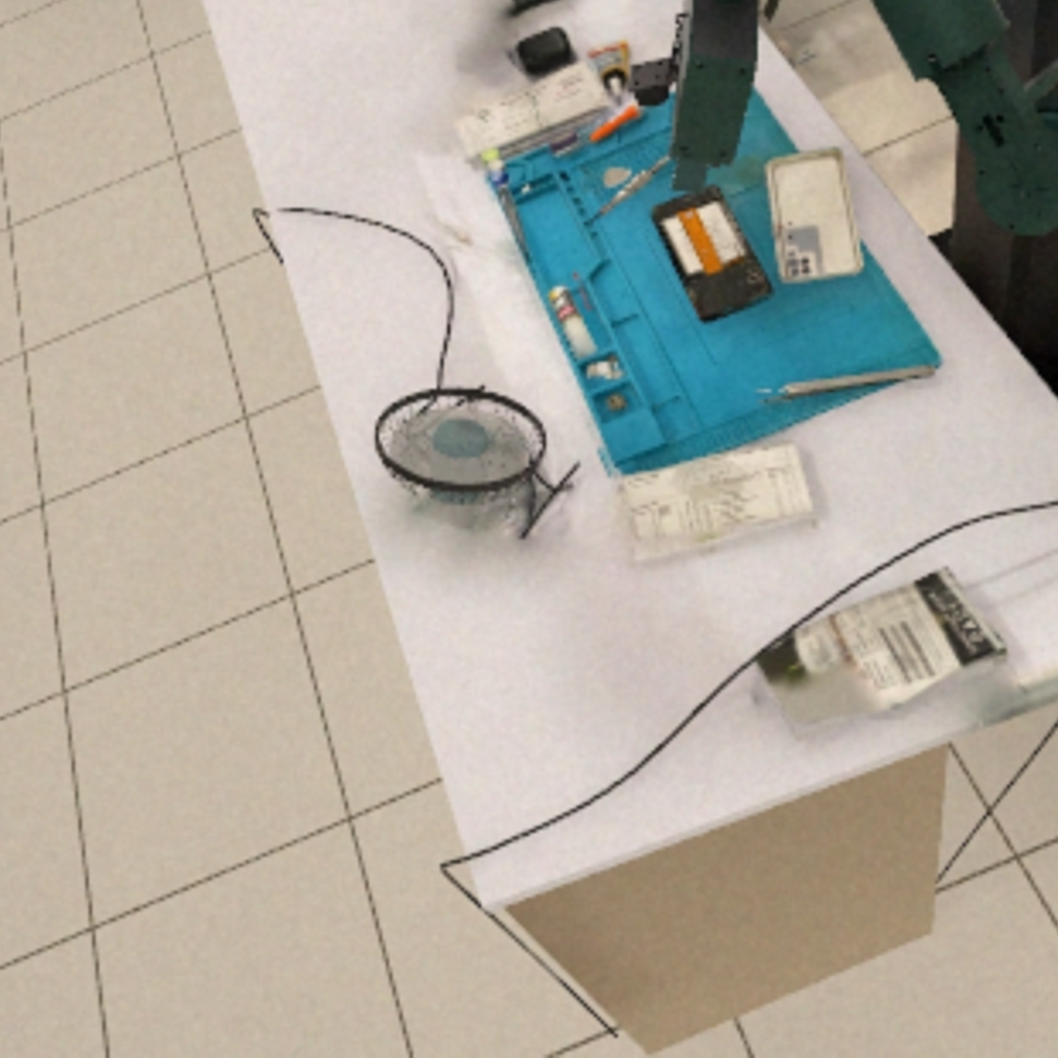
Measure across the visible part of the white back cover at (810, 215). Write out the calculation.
Actual size ≈ 7.9 cm
Opposite edges: (772, 222), (852, 209)
Apparent size = √((852 - 772)² + (222 - 209)²) = 81 px
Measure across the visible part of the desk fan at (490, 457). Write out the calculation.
Actual size ≈ 17.7 cm
Opposite edges: (382, 412), (562, 488)
Apparent size = √((562 - 382)² + (488 - 412)²) = 195 px
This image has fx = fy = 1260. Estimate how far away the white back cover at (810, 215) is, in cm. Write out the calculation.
Depth = focal length × actual size / apparent size = 1260 × 7.9 / 81 = 122.9 cm
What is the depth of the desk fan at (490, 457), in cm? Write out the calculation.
Depth = focal length × actual size / apparent size = 1260 × 17.7 / 195 = 114.4 cm
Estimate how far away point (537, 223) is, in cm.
133.0
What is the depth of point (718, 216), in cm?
126.2
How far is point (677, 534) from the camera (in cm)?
106.9
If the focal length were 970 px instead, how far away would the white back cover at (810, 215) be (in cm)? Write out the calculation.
Depth = focal length × actual size / apparent size = 970 × 7.9 / 81 = 94.6 cm
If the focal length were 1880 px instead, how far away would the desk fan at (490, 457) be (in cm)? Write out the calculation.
Depth = focal length × actual size / apparent size = 1880 × 17.7 / 195 = 170.6 cm
